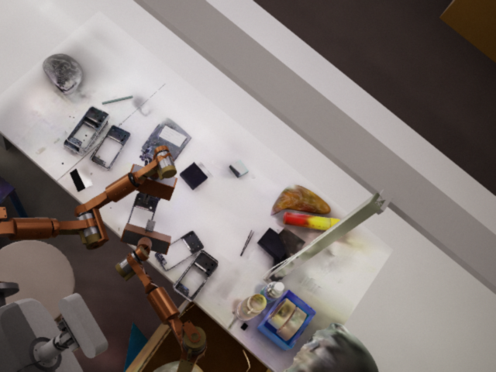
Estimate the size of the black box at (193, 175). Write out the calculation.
Physical span ~ 8.1 cm
Edge pixels: (186, 167), (200, 184)
Apparent span = sqrt((200 - 186)**2 + (184 - 167)**2) = 22 px
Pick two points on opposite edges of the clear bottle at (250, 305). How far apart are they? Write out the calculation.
Physical span ~ 6.6 cm
Edge pixels: (245, 299), (257, 314)
Apparent span = sqrt((257 - 245)**2 + (314 - 299)**2) = 19 px
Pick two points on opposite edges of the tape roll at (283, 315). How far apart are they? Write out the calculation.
Physical span ~ 10.5 cm
Edge pixels: (272, 325), (291, 301)
Apparent span = sqrt((291 - 272)**2 + (325 - 301)**2) = 31 px
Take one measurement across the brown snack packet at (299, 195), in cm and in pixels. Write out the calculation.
Physical span ~ 10.3 cm
Edge pixels: (299, 186), (300, 211)
Apparent span = sqrt((300 - 299)**2 + (211 - 186)**2) = 25 px
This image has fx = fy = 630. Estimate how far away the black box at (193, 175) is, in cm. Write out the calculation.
Distance = focal length * physical span / apparent span = 630 * 8.1 / 22 = 232.0 cm
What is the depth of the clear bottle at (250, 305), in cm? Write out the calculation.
Distance = focal length * physical span / apparent span = 630 * 6.6 / 19 = 218.8 cm
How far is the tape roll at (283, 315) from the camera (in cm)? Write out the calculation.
Distance = focal length * physical span / apparent span = 630 * 10.5 / 31 = 213.4 cm
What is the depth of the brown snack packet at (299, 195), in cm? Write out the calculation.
Distance = focal length * physical span / apparent span = 630 * 10.3 / 25 = 259.6 cm
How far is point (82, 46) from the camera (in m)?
2.457
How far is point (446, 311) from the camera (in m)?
2.459
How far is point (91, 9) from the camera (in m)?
2.524
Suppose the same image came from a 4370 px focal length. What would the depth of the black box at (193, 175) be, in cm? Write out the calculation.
Distance = focal length * physical span / apparent span = 4370 * 8.1 / 22 = 1609.0 cm
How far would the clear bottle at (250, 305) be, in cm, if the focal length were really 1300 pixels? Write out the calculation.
Distance = focal length * physical span / apparent span = 1300 * 6.6 / 19 = 451.6 cm
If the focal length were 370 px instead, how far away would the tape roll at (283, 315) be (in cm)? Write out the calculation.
Distance = focal length * physical span / apparent span = 370 * 10.5 / 31 = 125.3 cm
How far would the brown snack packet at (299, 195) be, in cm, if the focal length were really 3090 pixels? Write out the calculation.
Distance = focal length * physical span / apparent span = 3090 * 10.3 / 25 = 1273.1 cm
